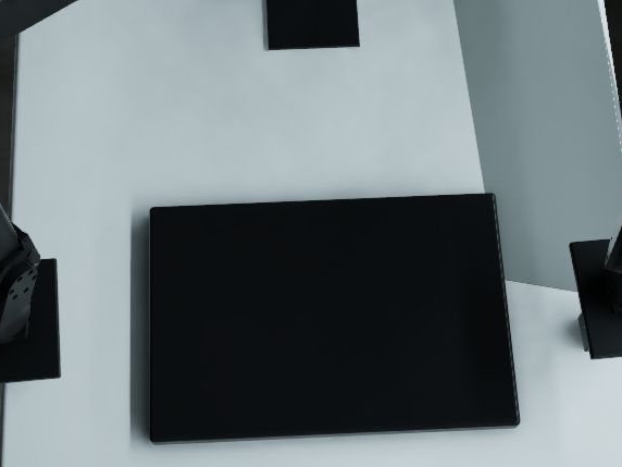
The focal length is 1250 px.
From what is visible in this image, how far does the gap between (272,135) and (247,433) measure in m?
0.35

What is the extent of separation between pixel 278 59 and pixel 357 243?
25.5 cm

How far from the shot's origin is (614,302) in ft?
3.89

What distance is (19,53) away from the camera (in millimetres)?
1456

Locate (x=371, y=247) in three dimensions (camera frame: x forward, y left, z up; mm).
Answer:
(1342, -65, -15)

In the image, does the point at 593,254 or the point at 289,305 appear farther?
the point at 289,305

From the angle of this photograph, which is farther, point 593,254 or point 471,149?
point 471,149

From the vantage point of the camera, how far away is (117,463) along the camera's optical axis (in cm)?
127.8

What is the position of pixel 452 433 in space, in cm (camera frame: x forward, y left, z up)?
(129.0, -14.7, -20.7)

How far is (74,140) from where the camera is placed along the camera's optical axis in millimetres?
1414

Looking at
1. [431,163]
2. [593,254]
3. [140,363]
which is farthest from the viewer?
[431,163]

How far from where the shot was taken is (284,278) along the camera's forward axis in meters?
1.33

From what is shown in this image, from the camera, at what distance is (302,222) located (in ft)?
4.44

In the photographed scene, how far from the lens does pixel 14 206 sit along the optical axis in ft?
4.54

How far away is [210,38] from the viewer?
1464mm

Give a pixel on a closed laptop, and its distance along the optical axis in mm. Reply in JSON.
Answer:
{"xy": [315, 282], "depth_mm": 1327}

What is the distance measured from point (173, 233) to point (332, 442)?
0.28 metres

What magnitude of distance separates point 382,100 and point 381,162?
0.258 ft
